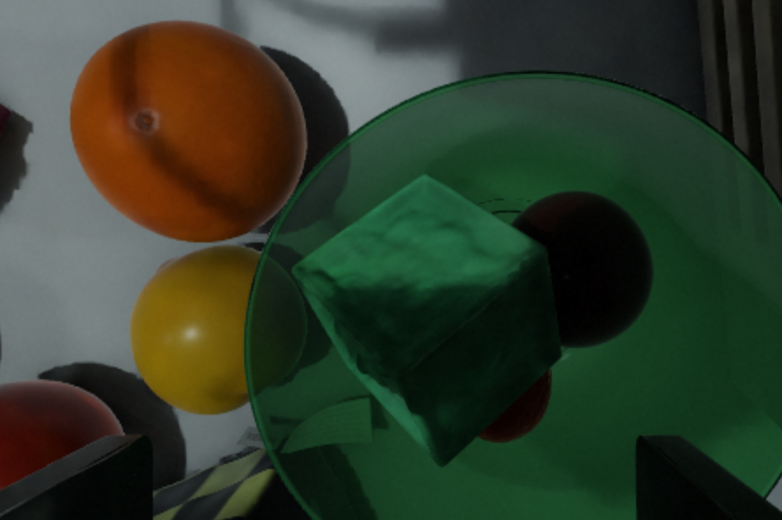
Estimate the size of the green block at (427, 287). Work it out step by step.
Actual size: about 7.5 cm
Edges: (362, 216), (523, 391)
Size in the image = sqrt((523 - 362)^2 + (391 - 216)^2) = 238 px
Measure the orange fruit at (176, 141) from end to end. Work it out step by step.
Actual size: about 6.5 cm
Edges: (112, 206), (265, 53)
Size in the image = sqrt((265 - 112)^2 + (206 - 53)^2) = 216 px
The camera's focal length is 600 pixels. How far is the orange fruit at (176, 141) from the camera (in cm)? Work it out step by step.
Distance = focal length * actual size / size in the image = 600 * 6.5 / 216 = 18.1 cm
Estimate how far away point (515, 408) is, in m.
0.20
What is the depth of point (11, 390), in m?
0.21
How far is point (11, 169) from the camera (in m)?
0.24
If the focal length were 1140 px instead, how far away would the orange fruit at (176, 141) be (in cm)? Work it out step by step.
Distance = focal length * actual size / size in the image = 1140 * 6.5 / 216 = 34.3 cm
